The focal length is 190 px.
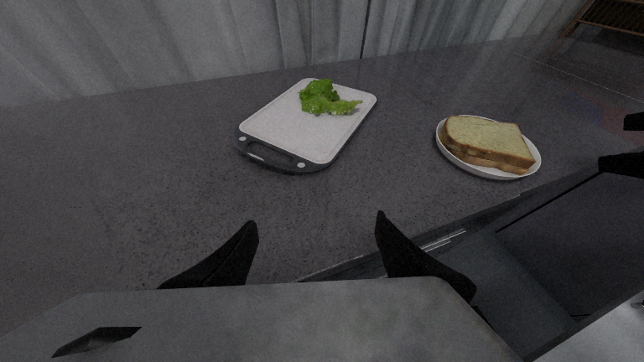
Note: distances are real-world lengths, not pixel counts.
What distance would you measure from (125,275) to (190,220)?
92 millimetres

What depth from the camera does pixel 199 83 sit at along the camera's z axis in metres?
0.564

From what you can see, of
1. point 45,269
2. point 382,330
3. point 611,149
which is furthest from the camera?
point 611,149

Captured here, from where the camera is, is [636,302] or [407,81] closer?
[636,302]

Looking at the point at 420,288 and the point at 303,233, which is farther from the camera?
the point at 303,233

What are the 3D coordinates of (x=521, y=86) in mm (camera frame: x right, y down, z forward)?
(584, -275, 563)

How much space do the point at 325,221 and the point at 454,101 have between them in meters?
0.489

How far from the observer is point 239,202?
31.3cm

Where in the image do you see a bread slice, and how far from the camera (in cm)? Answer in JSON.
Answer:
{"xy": [490, 144], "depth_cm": 34.5}

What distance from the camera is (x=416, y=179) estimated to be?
1.131ft

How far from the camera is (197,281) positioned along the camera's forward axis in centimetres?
8.9

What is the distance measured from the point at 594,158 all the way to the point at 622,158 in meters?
0.218

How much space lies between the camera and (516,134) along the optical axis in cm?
36.4

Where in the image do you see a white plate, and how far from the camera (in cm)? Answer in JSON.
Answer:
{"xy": [533, 168], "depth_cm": 33.9}

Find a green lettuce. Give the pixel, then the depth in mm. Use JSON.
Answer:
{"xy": [311, 100], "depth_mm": 476}

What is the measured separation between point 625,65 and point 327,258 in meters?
1.216

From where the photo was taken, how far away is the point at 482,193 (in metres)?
0.327

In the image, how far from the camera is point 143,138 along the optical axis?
41.0 centimetres

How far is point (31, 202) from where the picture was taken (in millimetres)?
311

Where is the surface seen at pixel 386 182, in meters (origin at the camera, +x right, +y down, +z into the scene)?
(0.115, 0.002, 0.341)
